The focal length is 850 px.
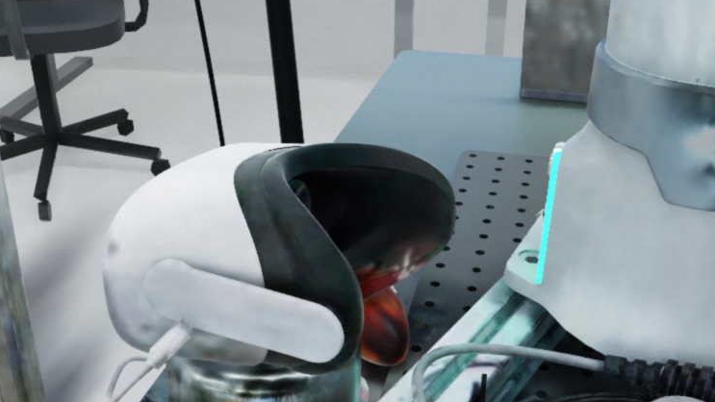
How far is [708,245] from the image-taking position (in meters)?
0.387

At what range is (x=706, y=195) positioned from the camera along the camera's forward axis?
377 millimetres

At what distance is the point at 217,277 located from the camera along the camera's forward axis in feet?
1.222

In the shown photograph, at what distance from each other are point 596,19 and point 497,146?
6.87 inches

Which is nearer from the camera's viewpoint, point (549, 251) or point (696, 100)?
point (696, 100)

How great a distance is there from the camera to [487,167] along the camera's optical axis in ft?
2.487

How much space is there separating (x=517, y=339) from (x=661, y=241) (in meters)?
0.102

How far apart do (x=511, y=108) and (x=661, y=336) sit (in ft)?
1.807

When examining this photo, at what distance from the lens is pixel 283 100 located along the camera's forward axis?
640mm

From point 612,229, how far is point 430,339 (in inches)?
6.06

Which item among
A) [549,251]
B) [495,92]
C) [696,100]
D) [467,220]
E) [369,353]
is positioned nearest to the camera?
[696,100]

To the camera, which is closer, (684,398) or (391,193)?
(684,398)

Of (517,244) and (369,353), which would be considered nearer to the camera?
(369,353)

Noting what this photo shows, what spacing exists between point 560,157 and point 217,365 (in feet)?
0.683

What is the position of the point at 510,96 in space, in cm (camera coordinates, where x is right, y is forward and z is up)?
(17.4, 96.6, 11.9)

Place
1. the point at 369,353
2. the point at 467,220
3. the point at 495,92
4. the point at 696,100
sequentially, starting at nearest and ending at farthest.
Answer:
1. the point at 696,100
2. the point at 369,353
3. the point at 467,220
4. the point at 495,92

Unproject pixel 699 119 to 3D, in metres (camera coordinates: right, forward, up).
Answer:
(0.147, 0.367, 0.035)

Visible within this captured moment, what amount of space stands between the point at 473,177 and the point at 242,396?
36.8 cm

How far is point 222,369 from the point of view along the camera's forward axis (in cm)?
43.9

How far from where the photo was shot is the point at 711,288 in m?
0.394

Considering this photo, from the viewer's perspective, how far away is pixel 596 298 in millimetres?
428

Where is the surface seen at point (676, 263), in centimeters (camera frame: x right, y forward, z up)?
(14.8, 39.6, -2.9)

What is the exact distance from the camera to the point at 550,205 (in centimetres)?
45.0
